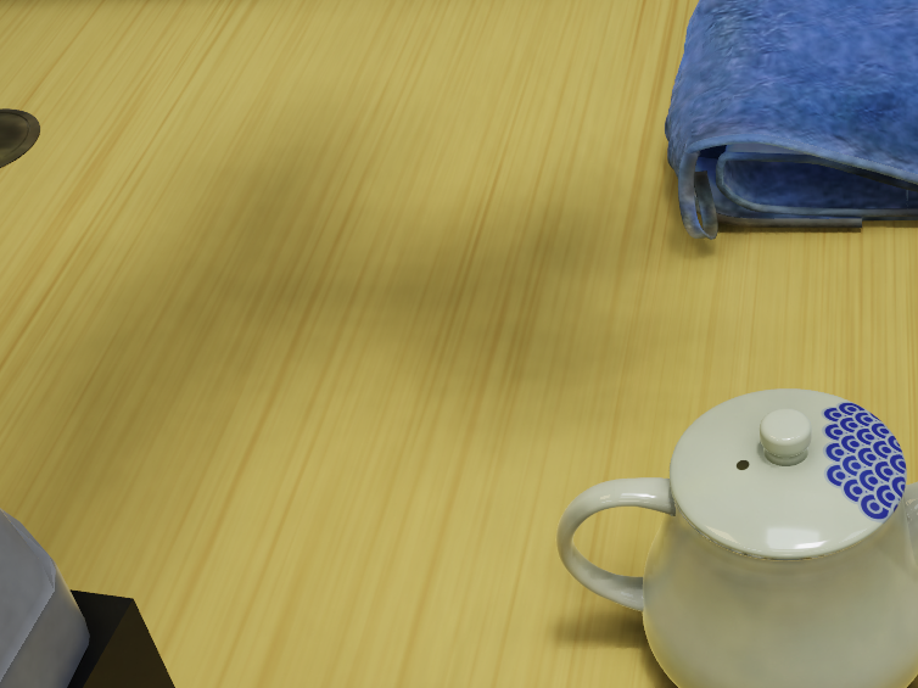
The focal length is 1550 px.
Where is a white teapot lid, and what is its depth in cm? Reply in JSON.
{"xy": [807, 481], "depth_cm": 40.4}
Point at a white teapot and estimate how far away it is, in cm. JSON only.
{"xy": [711, 630], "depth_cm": 41.7}
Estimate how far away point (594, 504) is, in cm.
42.4
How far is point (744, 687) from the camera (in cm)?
41.7
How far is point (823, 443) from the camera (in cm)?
41.4
